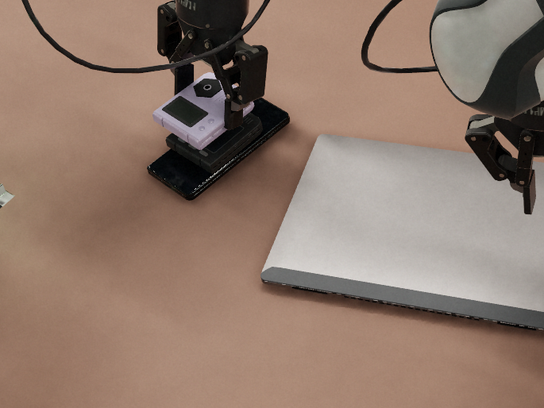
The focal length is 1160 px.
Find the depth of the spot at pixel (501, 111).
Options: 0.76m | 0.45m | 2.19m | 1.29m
0.76m

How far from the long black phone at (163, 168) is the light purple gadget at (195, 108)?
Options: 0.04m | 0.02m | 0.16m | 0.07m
0.07m

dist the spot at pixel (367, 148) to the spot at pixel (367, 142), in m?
0.01m.

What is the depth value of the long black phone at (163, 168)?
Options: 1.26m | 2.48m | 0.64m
1.26m

